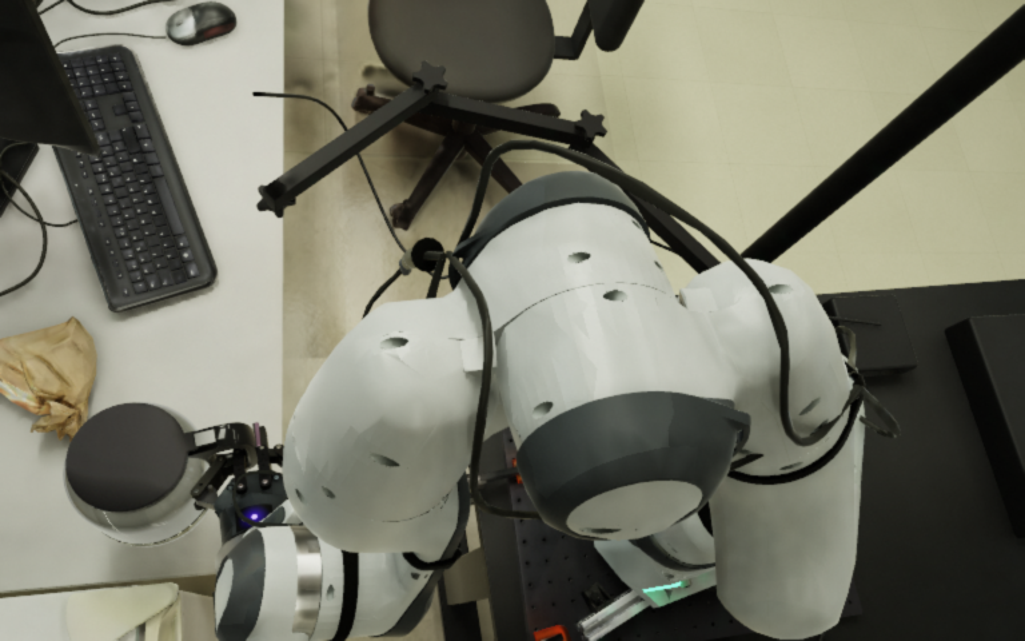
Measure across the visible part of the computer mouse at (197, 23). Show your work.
Physical size ≈ 11.6 cm
Opposite edges: (167, 34), (233, 12)
Size in the image = √((233 - 167)² + (34 - 12)²) = 70 px
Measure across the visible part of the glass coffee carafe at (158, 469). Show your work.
Physical size ≈ 16.8 cm
Opposite edges: (141, 547), (172, 408)
Size in the image = √((172 - 141)² + (547 - 408)²) = 142 px
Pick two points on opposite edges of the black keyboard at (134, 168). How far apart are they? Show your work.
Physical size ≈ 16.3 cm
Opposite edges: (68, 192), (174, 155)
Size in the image = √((174 - 68)² + (192 - 155)²) = 112 px
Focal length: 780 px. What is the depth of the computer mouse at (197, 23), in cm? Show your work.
Depth = focal length · physical size / size in the image = 780 · 11.6 / 70 = 129.3 cm
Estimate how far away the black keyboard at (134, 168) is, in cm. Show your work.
Depth = focal length · physical size / size in the image = 780 · 16.3 / 112 = 113.5 cm
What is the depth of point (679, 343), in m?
0.395
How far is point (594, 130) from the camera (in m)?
1.010
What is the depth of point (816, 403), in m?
0.450
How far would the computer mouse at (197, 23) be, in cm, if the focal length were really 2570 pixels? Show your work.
Depth = focal length · physical size / size in the image = 2570 · 11.6 / 70 = 425.9 cm
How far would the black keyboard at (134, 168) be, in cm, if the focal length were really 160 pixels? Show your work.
Depth = focal length · physical size / size in the image = 160 · 16.3 / 112 = 23.3 cm
